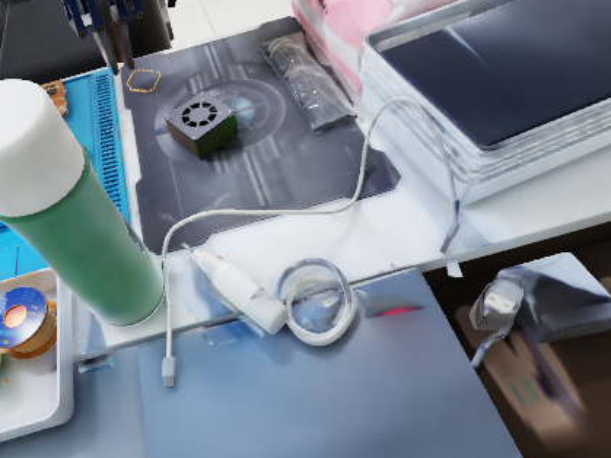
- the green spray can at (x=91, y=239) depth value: 0.260 m
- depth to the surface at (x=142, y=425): 0.309 m
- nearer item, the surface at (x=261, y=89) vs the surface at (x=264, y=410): The surface at (x=264, y=410)
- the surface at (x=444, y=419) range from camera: 0.313 m
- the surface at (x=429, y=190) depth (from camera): 0.428 m
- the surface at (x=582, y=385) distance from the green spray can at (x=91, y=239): 0.390 m
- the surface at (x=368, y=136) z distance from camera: 0.434 m
